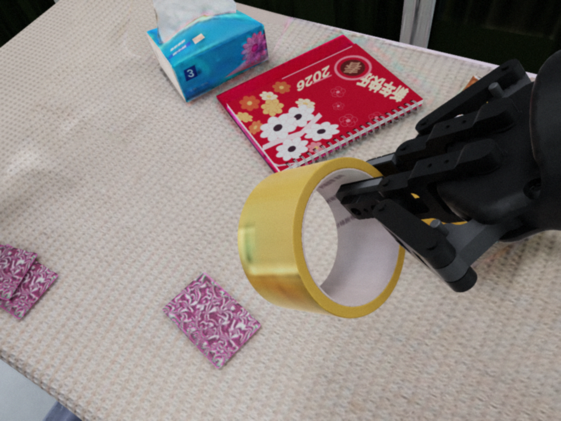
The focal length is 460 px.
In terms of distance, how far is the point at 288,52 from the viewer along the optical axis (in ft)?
2.18

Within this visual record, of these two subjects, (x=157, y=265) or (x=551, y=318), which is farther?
(x=157, y=265)

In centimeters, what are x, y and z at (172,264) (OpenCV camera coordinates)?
(-11.5, 5.8, 49.1)

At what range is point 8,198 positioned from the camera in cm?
56.7

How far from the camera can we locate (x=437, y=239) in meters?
0.18

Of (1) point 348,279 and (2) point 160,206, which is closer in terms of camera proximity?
(1) point 348,279

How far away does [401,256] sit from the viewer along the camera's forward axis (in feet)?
0.89

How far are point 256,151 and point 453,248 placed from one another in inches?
16.05

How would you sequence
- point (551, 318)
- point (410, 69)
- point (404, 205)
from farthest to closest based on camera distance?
point (410, 69) > point (551, 318) > point (404, 205)

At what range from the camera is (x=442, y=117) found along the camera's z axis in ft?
0.81

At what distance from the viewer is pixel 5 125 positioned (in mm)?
640

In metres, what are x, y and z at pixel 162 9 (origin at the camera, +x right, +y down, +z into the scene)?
(-0.158, -0.269, 0.615)

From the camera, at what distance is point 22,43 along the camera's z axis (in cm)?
74.7

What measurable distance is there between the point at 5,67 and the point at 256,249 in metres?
0.67

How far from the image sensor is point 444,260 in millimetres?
180

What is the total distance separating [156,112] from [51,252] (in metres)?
0.23

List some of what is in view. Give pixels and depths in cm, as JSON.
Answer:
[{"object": "pink patterned square", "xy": [199, 316], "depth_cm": 45.2}, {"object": "yellow tape roll", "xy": [355, 268], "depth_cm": 28.8}, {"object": "red spiral calendar notebook", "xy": [297, 95], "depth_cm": 59.6}]

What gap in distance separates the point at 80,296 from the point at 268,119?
0.979 feet
